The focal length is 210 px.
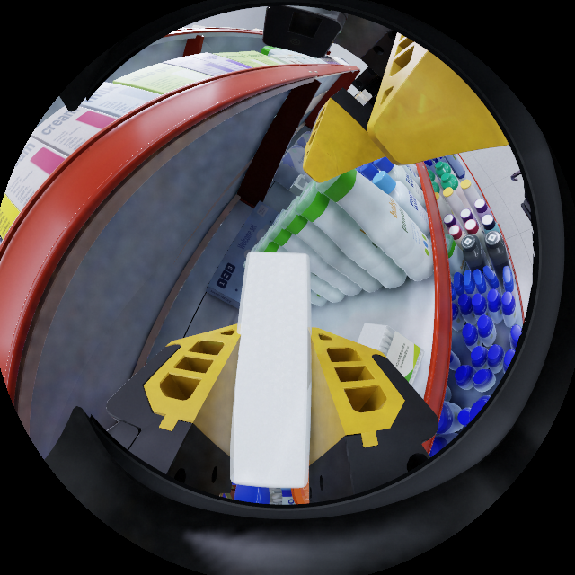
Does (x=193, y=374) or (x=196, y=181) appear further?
(x=196, y=181)

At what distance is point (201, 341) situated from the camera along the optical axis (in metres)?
0.073

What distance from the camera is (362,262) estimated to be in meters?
0.244

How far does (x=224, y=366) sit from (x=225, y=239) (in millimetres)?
621

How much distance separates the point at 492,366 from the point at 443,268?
0.247 metres

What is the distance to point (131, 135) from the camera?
0.246ft

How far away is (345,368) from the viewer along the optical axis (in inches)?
2.41

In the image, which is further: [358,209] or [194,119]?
[358,209]

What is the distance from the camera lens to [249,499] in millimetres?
144

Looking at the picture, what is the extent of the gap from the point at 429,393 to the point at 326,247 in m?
0.209

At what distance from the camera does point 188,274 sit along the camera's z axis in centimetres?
53.1

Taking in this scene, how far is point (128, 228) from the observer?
14.9cm

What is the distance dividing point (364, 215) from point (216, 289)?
1.377ft

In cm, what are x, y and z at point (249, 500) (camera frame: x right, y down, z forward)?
(-4.4, 24.5, 14.1)

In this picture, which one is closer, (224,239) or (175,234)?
(175,234)

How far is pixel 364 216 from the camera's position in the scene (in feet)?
0.622

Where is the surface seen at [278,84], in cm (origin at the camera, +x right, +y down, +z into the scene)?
(-1.0, -24.9, 16.5)
